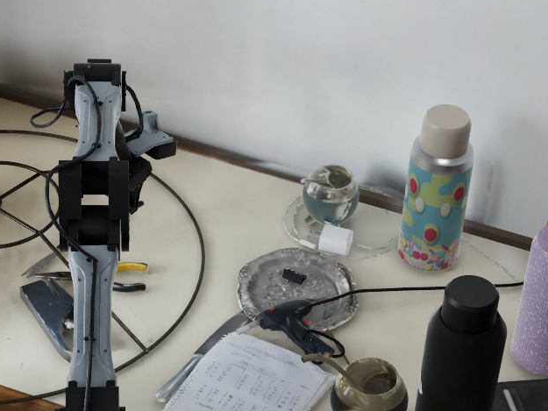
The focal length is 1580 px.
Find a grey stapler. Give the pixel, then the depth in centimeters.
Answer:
(49, 314), 227.2 centimeters

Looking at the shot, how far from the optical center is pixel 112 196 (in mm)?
2056

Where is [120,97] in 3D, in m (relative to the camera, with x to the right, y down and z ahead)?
(-0.213, -0.150, 2.201)

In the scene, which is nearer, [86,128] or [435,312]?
[435,312]

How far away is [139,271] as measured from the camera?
2378 mm

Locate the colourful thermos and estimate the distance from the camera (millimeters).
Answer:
(442, 221), 2355 millimeters

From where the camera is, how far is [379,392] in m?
2.074

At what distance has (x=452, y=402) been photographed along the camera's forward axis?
1.980 m

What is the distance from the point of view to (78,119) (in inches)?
86.68

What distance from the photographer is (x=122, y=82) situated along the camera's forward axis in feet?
7.324

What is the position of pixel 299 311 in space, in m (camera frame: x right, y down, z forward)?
(0.037, 0.155, 2.296)

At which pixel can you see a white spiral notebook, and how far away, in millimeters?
(218,395), 2175 millimeters

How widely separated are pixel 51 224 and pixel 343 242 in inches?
17.64

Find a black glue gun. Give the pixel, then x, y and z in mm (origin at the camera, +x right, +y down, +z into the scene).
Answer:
(278,317), at (6, 162, 2272)

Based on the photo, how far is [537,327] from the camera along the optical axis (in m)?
2.203

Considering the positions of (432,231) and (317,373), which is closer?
(317,373)

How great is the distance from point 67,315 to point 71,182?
0.298 metres

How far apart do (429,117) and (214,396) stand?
51.1cm

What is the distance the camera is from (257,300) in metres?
2.342

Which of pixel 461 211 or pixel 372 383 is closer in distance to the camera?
pixel 372 383

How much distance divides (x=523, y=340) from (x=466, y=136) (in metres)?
0.307
